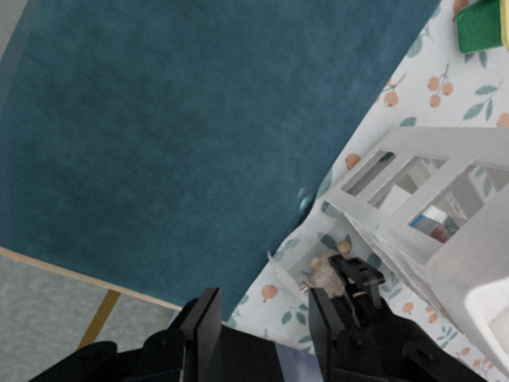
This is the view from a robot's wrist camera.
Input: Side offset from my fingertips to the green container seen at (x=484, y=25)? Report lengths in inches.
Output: Right 10.4 in.
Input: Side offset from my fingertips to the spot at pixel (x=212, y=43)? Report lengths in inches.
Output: Left 2.5 in.
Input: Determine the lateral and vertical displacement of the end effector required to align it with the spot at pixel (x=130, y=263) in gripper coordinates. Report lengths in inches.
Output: Left 7.1 in and down 1.6 in.
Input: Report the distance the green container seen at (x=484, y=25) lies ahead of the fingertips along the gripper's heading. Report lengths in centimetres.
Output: ~18.3 cm.
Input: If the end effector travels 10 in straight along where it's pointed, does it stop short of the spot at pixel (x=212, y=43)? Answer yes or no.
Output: No.
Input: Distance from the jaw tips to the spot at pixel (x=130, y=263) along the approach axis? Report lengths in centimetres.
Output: ~19.6 cm.
